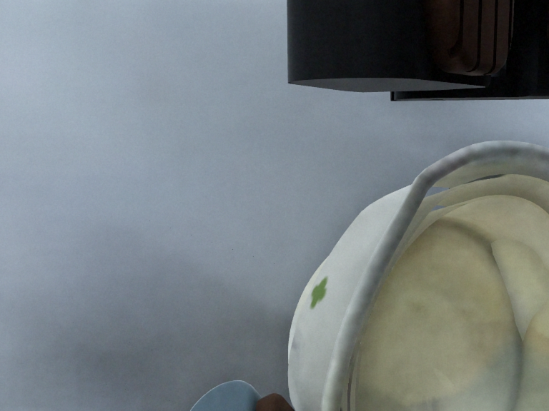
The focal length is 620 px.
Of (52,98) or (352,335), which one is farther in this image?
(52,98)

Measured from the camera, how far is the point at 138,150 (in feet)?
0.429

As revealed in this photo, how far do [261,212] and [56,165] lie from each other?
0.045m

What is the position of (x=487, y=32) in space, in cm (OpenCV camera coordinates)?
(1.8, -1.5, 5.3)

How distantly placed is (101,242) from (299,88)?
57mm

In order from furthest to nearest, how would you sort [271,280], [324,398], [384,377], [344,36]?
[271,280], [384,377], [324,398], [344,36]

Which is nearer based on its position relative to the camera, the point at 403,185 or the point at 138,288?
the point at 138,288

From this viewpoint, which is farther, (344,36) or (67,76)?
(67,76)

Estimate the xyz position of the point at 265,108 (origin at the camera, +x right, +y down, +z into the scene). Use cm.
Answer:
(-0.2, -2.2, 14.2)

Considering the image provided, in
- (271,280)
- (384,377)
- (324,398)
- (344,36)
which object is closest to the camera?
(344,36)

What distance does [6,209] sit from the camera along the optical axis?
121 millimetres

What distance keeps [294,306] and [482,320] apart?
4.2 cm

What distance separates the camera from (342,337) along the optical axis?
8.4cm

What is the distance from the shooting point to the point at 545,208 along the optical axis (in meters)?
0.110

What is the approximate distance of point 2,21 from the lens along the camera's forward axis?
0.121 m

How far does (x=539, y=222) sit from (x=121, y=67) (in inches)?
3.44

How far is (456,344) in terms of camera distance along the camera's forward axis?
124 mm

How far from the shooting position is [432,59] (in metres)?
0.050

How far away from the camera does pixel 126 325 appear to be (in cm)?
13.0

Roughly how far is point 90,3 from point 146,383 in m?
0.079

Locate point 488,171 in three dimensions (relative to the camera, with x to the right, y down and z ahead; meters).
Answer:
(0.037, -0.006, 0.106)

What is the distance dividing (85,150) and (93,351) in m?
0.041

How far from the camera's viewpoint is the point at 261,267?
142 millimetres
